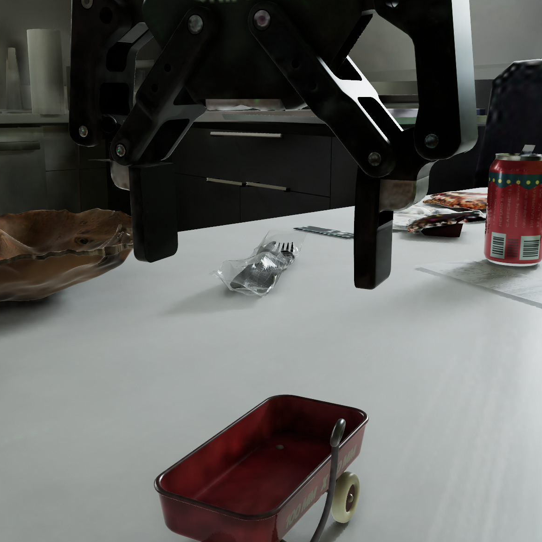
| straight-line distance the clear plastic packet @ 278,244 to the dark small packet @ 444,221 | 267 mm |
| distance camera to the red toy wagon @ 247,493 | 285 mm |
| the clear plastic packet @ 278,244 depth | 838 mm |
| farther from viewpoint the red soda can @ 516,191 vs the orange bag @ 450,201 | the orange bag |
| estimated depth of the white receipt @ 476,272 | 767 mm |
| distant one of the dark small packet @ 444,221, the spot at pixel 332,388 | the dark small packet @ 444,221 |
